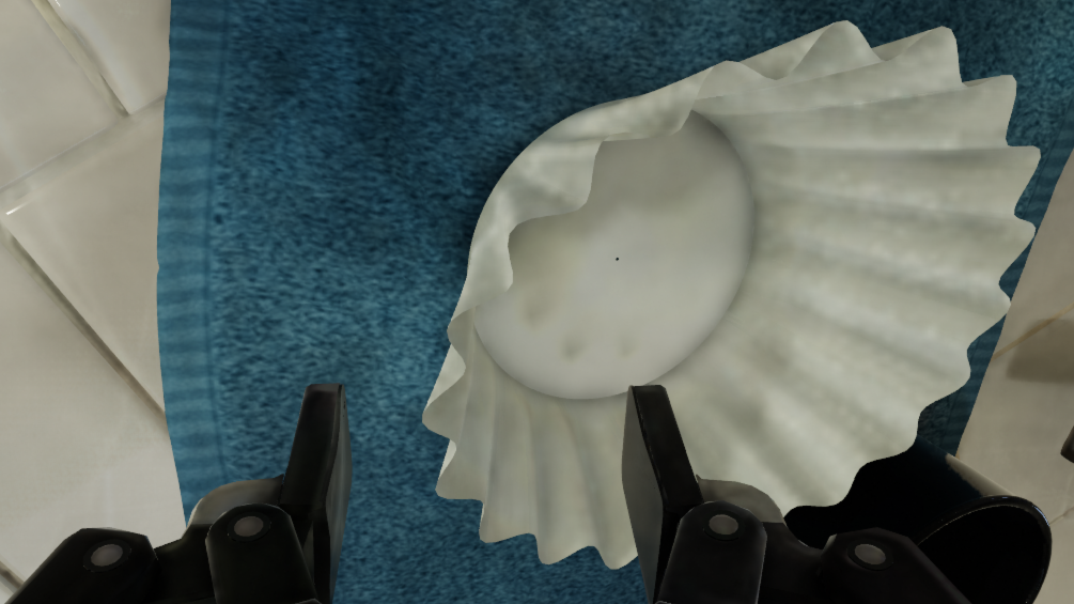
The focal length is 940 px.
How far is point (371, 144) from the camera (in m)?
0.23
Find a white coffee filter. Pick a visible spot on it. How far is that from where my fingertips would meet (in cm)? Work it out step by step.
Where the fingertips would meet: at (485, 417), depth: about 17.9 cm
White coffee filter: at (856, 238), depth: about 24.5 cm
Ahead = object depth - fingertip depth = 24.5 - 17.9 = 6.6 cm
Right of the fingertips: about 9.8 cm
Down from the fingertips: about -4.1 cm
Distance = sqrt(ahead^2 + right^2 + down^2) = sqrt(6.6^2 + 9.8^2 + (-4.1)^2) = 12.5 cm
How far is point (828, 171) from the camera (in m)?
0.24
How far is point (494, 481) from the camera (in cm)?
23.8
